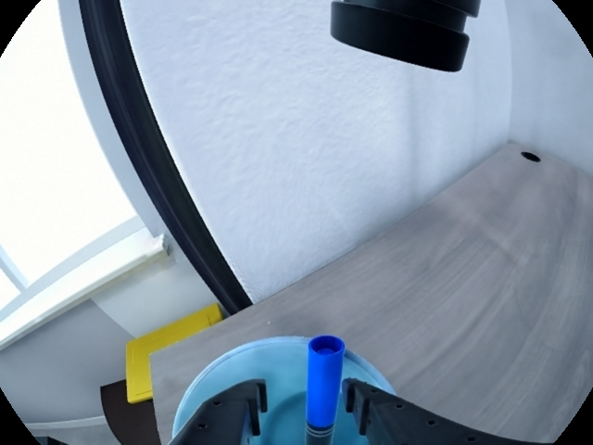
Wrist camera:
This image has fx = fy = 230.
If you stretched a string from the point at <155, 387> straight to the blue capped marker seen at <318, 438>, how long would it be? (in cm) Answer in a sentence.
The straight-line distance between the point at <155, 387> and the blue capped marker seen at <318, 438> is 20.4 cm.
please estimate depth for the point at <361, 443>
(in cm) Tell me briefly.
The scene depth at the point at <361, 443> is 11.1 cm.
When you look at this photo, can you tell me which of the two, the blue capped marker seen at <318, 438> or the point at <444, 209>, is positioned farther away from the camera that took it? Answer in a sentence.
Looking at the blue capped marker seen at <318, 438> and the point at <444, 209>, the one further back is the point at <444, 209>.
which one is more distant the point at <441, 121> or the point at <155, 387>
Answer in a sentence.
For the point at <441, 121> versus the point at <155, 387>, the deeper object is the point at <441, 121>.
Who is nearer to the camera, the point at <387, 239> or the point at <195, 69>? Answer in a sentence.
From the camera's viewpoint, the closer of the point at <387, 239> and the point at <195, 69> is the point at <195, 69>.
